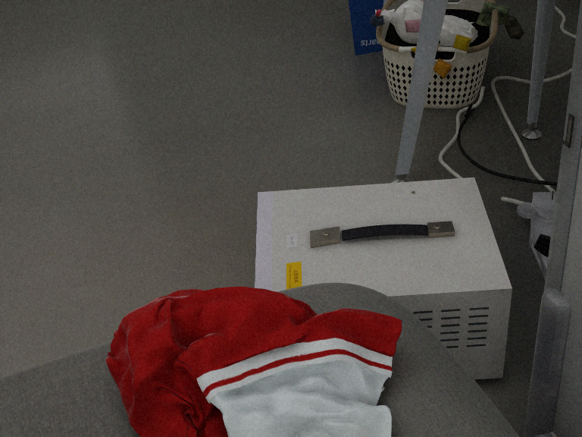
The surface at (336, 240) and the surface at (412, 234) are 0.10 m apart.
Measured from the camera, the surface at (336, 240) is 1.12 m away.
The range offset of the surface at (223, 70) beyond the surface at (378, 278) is 0.88 m.
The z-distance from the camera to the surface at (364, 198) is 1.20 m.
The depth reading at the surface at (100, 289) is 1.35 m.
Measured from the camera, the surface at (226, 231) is 1.45 m away.
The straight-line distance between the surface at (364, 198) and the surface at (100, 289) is 0.46 m.
